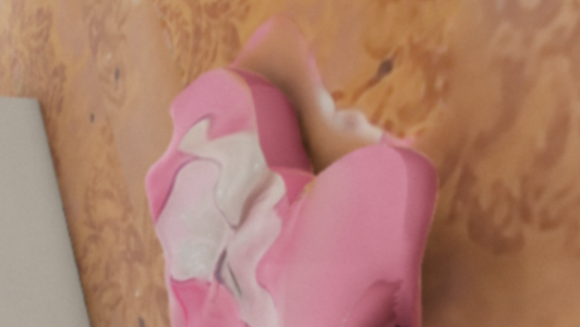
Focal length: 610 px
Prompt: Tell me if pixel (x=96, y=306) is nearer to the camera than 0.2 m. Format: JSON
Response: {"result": false}

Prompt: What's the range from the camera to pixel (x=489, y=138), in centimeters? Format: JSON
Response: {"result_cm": 21.5}

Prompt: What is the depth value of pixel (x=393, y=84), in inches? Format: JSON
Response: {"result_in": 9.9}

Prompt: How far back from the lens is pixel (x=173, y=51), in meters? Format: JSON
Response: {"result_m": 0.396}

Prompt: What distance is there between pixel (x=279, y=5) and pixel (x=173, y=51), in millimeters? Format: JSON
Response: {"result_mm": 109}

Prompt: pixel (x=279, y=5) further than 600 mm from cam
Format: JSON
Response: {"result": false}

